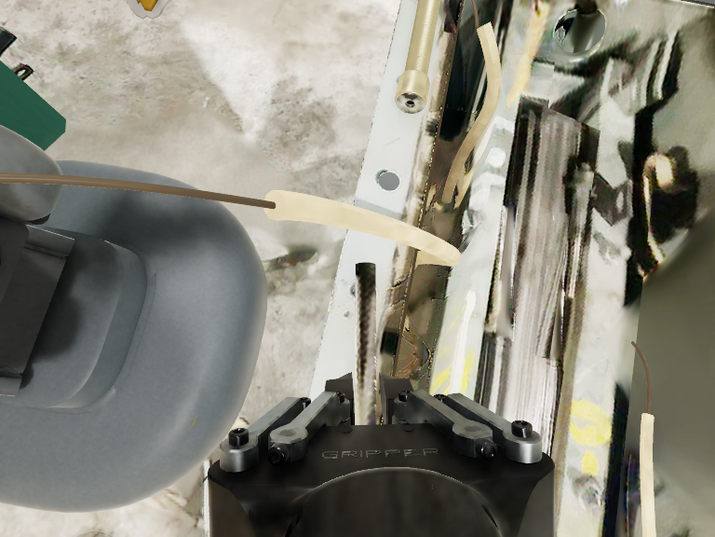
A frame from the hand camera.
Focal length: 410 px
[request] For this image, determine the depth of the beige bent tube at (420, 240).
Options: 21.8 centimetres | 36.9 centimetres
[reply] 21.8 centimetres
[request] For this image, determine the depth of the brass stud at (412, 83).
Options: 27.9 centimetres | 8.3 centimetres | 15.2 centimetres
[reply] 27.9 centimetres
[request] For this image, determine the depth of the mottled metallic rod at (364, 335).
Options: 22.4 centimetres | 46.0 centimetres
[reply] 22.4 centimetres
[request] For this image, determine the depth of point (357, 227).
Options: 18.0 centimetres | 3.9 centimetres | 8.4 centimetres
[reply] 18.0 centimetres
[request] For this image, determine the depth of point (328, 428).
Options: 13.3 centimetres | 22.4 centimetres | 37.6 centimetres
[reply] 13.3 centimetres
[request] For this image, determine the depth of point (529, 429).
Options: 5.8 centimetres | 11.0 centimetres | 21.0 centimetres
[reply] 11.0 centimetres
